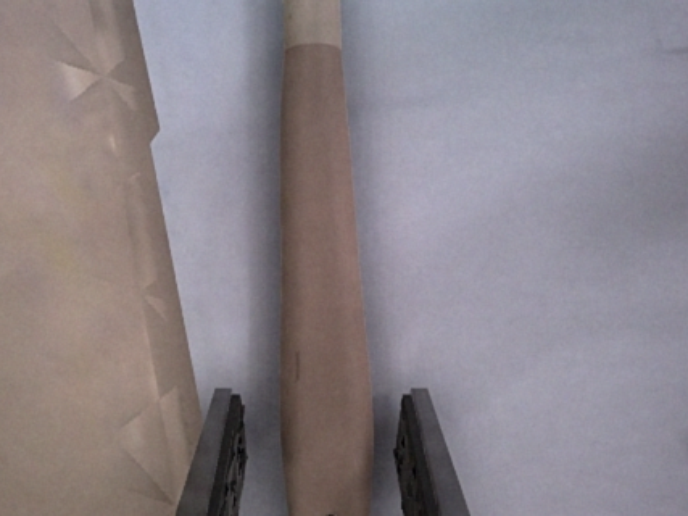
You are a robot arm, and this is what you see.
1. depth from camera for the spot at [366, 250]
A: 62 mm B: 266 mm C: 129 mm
C
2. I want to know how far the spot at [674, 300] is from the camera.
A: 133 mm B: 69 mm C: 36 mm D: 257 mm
A
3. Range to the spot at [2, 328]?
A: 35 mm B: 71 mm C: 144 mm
C
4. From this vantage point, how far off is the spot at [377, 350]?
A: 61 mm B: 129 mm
B
